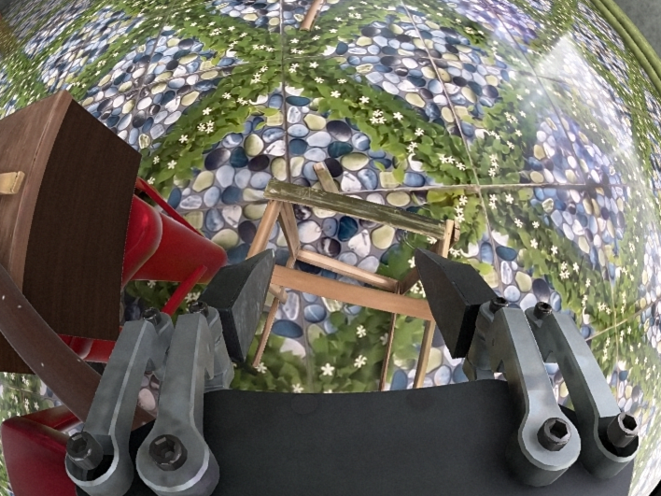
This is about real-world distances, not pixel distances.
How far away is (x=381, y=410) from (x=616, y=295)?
0.953 m

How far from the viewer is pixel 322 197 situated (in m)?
0.333

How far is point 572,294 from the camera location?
556mm

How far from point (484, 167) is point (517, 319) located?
67.3cm

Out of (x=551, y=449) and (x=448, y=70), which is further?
(x=448, y=70)

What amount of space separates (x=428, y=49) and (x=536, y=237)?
59.5 cm

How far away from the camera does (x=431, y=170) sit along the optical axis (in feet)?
1.981

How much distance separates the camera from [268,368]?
49.8cm

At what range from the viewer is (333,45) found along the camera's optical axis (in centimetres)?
68.3

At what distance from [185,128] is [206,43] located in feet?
1.054

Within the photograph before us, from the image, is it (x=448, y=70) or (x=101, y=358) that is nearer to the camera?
(x=101, y=358)

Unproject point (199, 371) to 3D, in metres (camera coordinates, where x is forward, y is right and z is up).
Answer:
(0.047, -0.023, -0.022)

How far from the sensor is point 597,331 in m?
0.537

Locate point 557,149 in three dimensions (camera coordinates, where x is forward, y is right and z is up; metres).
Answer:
(0.651, 0.646, 0.279)

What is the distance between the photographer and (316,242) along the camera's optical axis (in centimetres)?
55.5

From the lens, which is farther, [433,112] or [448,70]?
[448,70]

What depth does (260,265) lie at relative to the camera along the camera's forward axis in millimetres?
108
